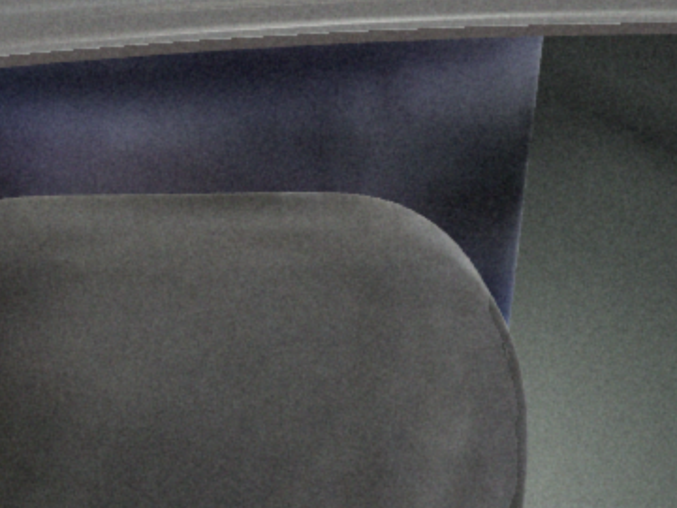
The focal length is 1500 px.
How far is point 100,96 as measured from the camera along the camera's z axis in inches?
7.10

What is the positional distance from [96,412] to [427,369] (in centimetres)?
2.7

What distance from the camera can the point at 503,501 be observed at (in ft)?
0.425

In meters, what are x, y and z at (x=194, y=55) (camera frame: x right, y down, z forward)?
(-0.017, -0.024, 0.182)

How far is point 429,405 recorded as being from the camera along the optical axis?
123mm

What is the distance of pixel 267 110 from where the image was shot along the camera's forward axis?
18.3cm

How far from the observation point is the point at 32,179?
18.3 cm

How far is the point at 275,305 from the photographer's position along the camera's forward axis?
12.0cm

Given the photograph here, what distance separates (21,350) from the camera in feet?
0.384

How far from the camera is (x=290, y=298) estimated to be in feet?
0.395

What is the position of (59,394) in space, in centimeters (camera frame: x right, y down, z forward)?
(-2.2, 1.1, 11.7)

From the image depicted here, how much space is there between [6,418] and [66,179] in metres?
0.071

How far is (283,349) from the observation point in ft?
0.392

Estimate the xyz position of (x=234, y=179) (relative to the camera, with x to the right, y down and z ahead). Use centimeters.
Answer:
(-1.3, -0.9, 18.6)
